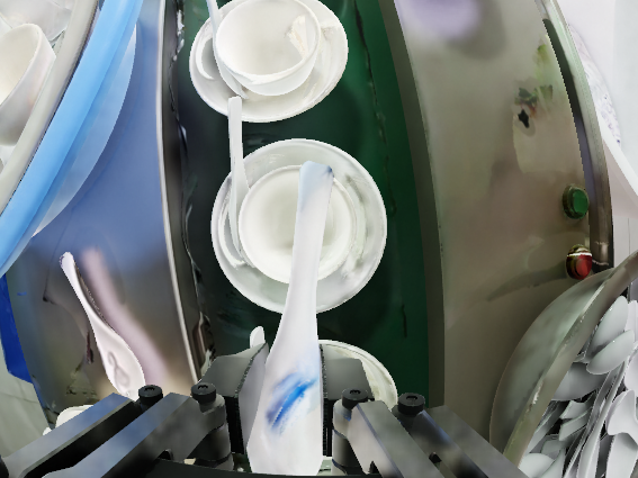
[request] I'm teleoperating. How do I nudge the gripper in its own frame to get to the white spoon located at (x=111, y=346)?
[reply] Left by 15 centimeters, down by 4 centimeters, forward by 8 centimeters.
[request] wrist camera: gripper needs up or down to point at the cup located at (x=278, y=47)?
[reply] Up.
[request] From the wrist camera, does the cup located at (x=278, y=47) show up left or right of the gripper?
[reply] Left.
[request] How far away along the pointing direction is the cup located at (x=278, y=47) from the gripper fingertips?
[reply] 11 centimeters.
